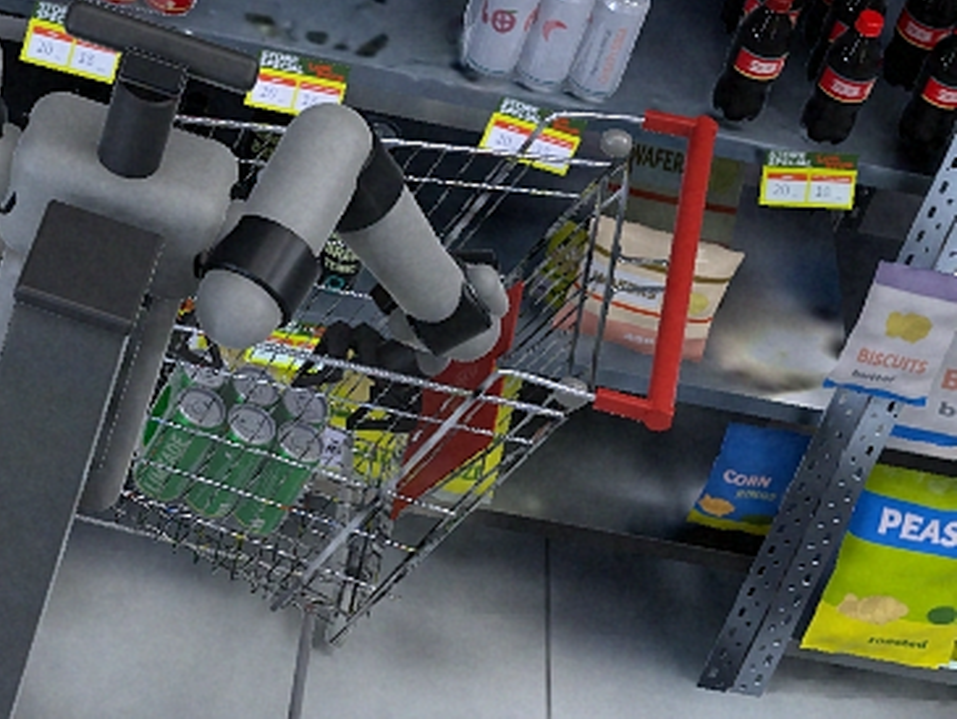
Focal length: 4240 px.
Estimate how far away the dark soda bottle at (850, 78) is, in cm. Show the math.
True size ≈ 5.8 cm
Endpoints: (820, 66), (870, 87)
Size in pixels = √((870 - 820)² + (87 - 66)²) = 54 px
Depth = focal length · true size / size in pixels = 4240 · 5.8 / 54 = 455.4 cm
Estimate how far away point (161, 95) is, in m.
3.766
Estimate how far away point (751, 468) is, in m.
5.079
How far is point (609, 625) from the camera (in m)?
5.328
